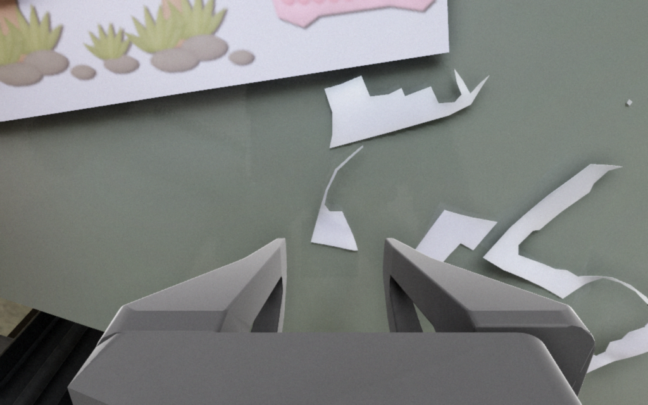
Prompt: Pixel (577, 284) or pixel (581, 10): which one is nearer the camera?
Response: Pixel (581, 10)

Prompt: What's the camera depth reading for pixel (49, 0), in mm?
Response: 131 mm

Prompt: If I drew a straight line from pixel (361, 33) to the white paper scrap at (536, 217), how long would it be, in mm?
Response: 95 mm

